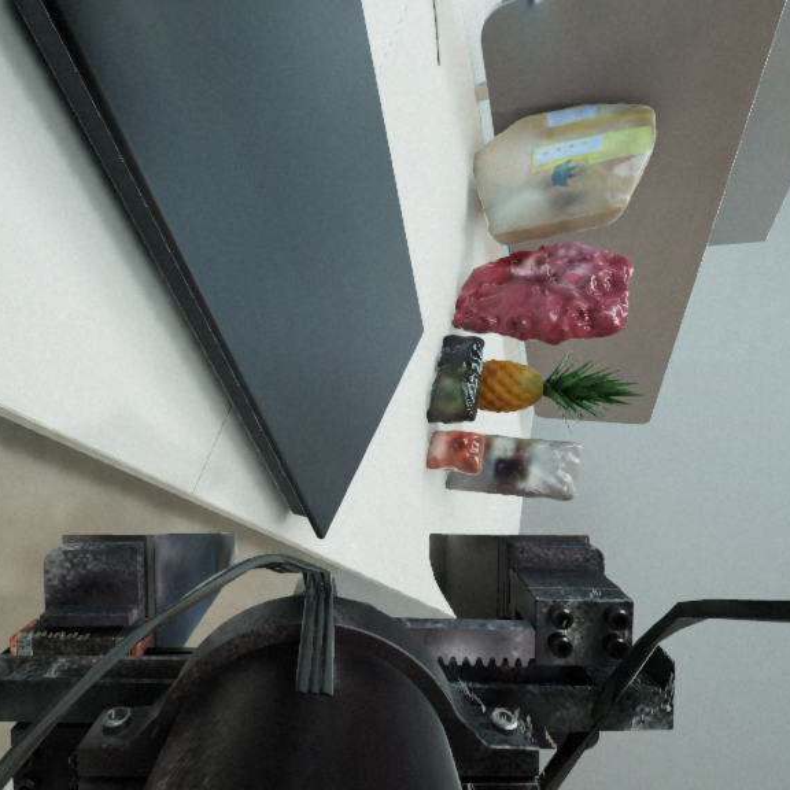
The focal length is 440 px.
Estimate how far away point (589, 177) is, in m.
0.566
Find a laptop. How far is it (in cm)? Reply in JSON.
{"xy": [265, 120], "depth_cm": 21.2}
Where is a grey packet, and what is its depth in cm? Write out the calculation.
Pixel: (541, 471)
Endpoints: (510, 494), (516, 437)
Apparent span = √((516 − 510)² + (494 − 437)²) = 57 px
True span ≈ 8.1 cm
Distance from the camera = focal length × true span / apparent span = 440 × 8.1 / 57 = 62.5 cm
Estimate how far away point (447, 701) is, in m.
0.084
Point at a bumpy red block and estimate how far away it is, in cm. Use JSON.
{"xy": [561, 298], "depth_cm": 54.9}
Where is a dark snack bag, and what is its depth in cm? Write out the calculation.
Pixel: (456, 355)
Endpoints: (434, 377), (479, 383)
Apparent span = √((479 − 434)² + (383 − 377)²) = 45 px
True span ≈ 5.5 cm
Distance from the camera = focal length × true span / apparent span = 440 × 5.5 / 45 = 53.8 cm
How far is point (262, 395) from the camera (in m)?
0.218
